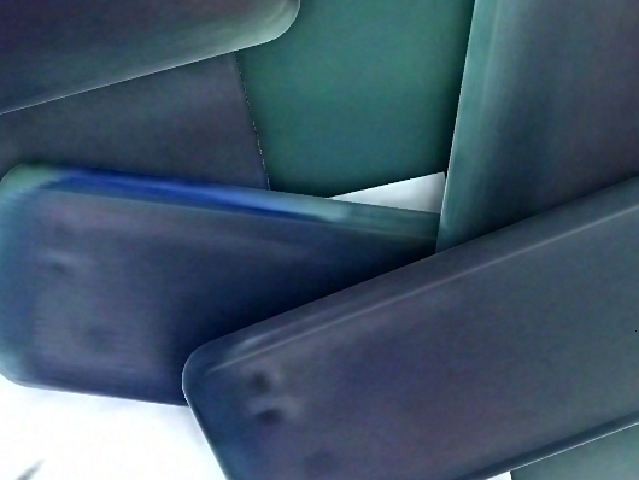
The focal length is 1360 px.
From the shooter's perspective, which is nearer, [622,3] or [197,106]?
[622,3]

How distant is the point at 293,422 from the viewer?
30.3cm

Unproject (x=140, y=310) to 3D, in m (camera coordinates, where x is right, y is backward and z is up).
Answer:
(-0.041, -0.313, -0.016)

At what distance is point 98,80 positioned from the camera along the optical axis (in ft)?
0.960

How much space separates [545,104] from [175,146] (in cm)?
8.3

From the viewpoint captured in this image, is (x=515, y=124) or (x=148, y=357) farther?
(x=148, y=357)

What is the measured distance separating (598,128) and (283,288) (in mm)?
79

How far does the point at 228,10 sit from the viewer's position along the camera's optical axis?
0.284 m

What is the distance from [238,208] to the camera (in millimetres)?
306

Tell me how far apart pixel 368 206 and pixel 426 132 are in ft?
0.070

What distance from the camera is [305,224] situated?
306mm

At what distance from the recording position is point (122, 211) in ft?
1.007

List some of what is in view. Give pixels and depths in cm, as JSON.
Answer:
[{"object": "dark rounded slab", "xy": [464, 398], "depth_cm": 30.2}]

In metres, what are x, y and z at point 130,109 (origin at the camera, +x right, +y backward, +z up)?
(-0.042, -0.306, 0.029)

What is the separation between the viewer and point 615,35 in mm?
284

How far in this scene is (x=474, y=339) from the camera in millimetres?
297

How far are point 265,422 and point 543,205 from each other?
0.256 feet
